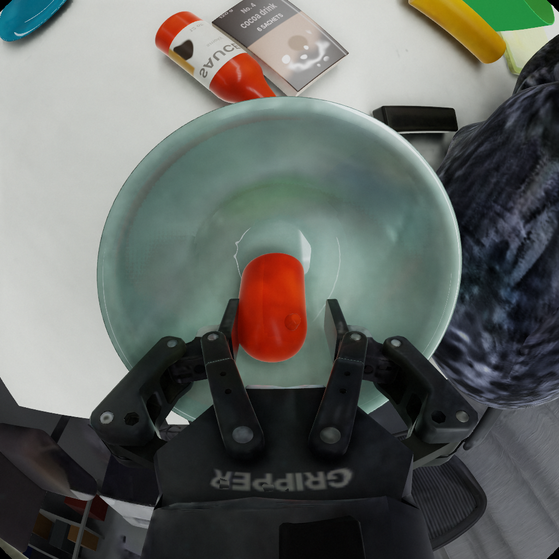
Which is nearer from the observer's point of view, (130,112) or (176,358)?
(176,358)

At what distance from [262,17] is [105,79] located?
116mm

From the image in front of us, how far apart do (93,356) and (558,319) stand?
339 mm

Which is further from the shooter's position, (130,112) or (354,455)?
(130,112)

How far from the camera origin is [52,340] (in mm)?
192

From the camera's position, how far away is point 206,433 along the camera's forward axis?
0.07 m

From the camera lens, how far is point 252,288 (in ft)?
0.49

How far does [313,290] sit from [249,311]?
0.219 ft

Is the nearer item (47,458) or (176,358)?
(176,358)

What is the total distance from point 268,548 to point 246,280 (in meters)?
0.14

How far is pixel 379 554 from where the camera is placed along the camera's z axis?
0.03 m

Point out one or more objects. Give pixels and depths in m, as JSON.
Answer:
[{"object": "red hot sauce bottle", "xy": [224, 78], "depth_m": 0.113}, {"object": "yellow squeeze bottle", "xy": [453, 32], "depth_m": 0.115}, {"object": "red rounded capsule", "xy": [263, 308], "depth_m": 0.139}]

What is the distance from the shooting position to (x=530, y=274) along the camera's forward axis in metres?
0.08

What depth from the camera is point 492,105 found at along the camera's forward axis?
15.4 cm

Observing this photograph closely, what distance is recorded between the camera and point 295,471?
0.201 ft

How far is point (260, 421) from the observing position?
7.8cm

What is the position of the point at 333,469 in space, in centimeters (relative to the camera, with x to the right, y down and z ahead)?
(1.5, 5.4, 6.1)

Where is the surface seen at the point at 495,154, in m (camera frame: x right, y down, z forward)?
(0.096, -0.056, 0.082)
